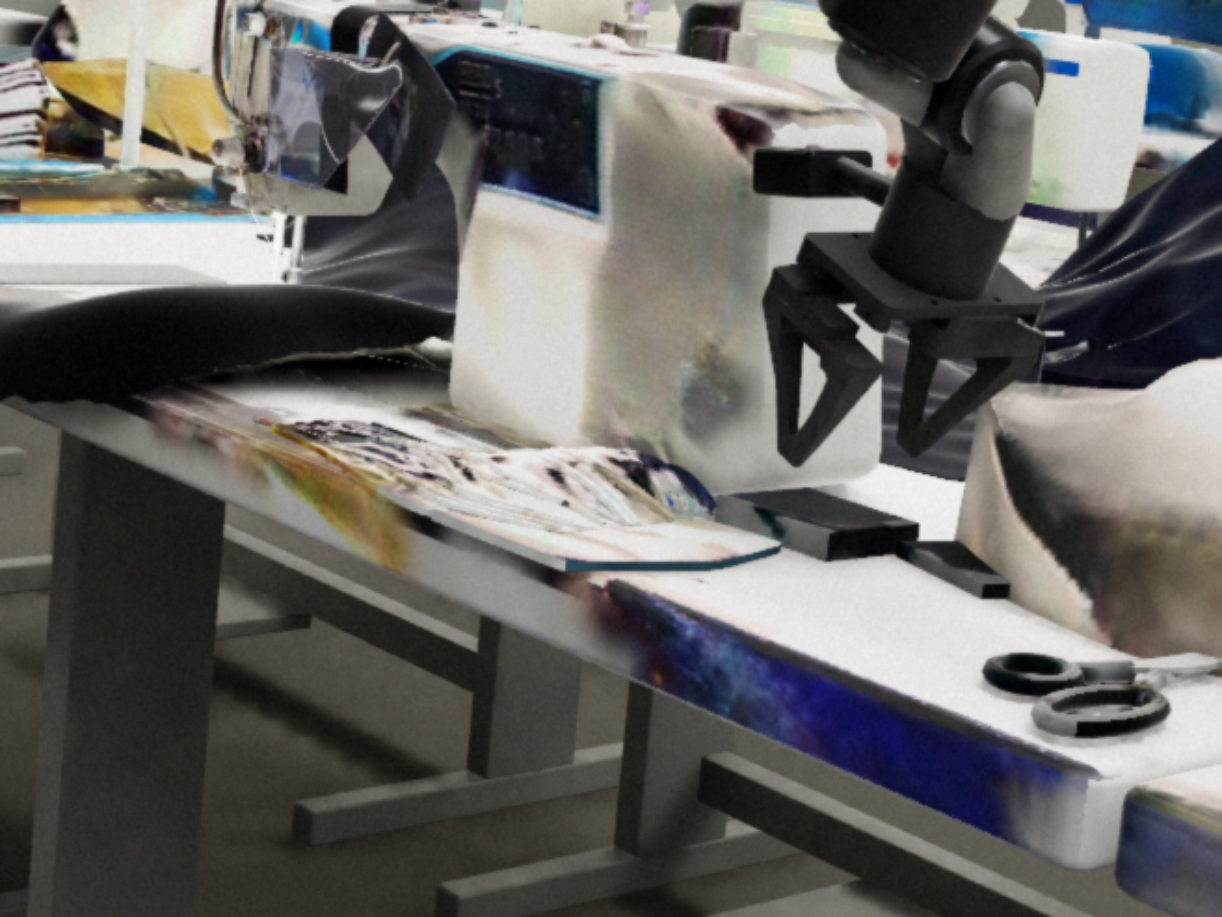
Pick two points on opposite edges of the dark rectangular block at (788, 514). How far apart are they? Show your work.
Real size ≈ 8.7 cm
Endpoints: (724, 494), (896, 549)
Size in pixels = √((896 − 724)² + (549 − 494)²) = 181 px
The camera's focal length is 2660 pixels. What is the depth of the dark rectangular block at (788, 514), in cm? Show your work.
Depth = focal length × real size / size in pixels = 2660 × 8.7 / 181 = 127.9 cm
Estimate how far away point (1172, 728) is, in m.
1.018
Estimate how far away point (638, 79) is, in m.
1.368
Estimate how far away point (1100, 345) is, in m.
1.897
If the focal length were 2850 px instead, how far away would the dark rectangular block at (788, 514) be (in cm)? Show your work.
Depth = focal length × real size / size in pixels = 2850 × 8.7 / 181 = 137.0 cm
